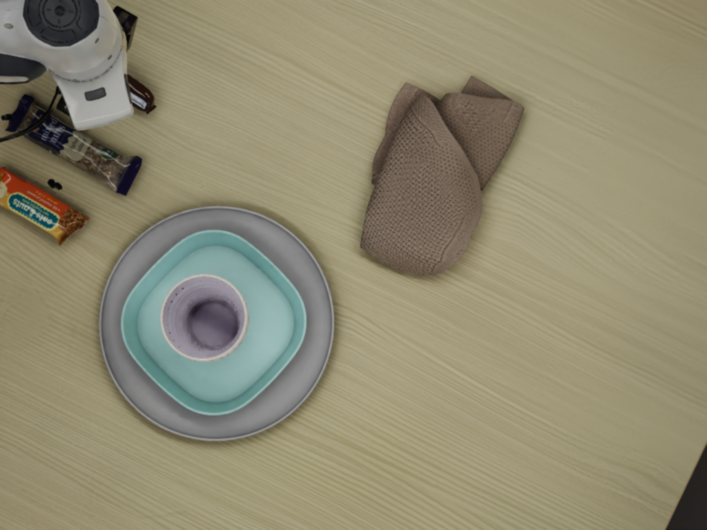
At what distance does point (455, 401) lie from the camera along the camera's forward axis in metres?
2.155

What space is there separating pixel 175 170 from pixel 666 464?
64.5cm

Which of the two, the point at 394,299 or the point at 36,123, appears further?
the point at 394,299

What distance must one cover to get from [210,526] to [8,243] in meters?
0.394

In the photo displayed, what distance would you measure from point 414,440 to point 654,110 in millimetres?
463

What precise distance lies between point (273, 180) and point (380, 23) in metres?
0.218

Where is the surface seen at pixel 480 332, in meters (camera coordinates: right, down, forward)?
(0.143, 0.076, 2.163)

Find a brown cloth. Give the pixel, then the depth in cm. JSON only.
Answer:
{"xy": [469, 143], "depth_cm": 216.3}

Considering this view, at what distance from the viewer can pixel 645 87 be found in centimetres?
218.9

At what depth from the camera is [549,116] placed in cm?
218.7

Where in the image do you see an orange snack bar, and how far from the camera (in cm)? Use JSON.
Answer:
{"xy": [37, 210], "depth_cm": 216.2}

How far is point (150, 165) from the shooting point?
2.190m

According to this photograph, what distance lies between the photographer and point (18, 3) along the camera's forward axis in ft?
6.028

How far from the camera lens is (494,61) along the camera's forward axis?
219.5 cm

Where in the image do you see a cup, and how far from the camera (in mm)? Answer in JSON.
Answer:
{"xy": [189, 312], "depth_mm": 2132}

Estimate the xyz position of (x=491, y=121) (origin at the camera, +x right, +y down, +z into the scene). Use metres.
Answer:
(0.155, -0.162, 2.163)

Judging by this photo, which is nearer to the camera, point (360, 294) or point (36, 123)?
point (36, 123)

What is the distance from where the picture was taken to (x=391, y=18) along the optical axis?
220.3 centimetres

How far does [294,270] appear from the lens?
7.123ft
